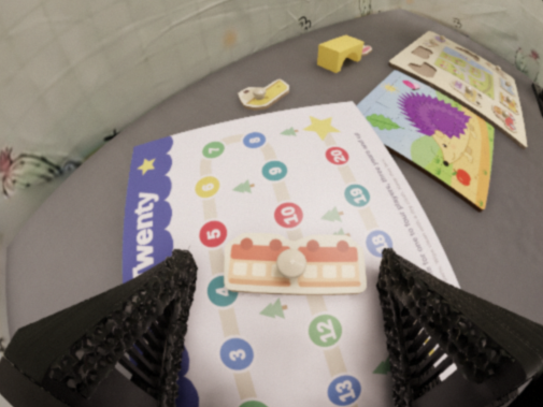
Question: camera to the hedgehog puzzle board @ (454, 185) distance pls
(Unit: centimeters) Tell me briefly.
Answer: Maybe 16.2 cm.

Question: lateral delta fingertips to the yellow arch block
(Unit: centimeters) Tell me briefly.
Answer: Around 5.4 cm right.

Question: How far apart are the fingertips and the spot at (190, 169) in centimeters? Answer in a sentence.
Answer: I'd put it at 7.9 cm.

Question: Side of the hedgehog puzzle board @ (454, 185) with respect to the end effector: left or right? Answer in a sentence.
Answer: For the hedgehog puzzle board @ (454, 185), it's right.

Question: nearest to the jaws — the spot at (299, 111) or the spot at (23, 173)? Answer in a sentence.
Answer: The spot at (299, 111) is closer.

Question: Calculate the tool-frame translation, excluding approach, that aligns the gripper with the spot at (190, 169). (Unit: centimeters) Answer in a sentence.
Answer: The gripper should go 5.6 cm left and 2.2 cm up.

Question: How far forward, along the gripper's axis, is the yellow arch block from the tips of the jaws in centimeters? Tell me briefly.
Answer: About 20.5 cm.

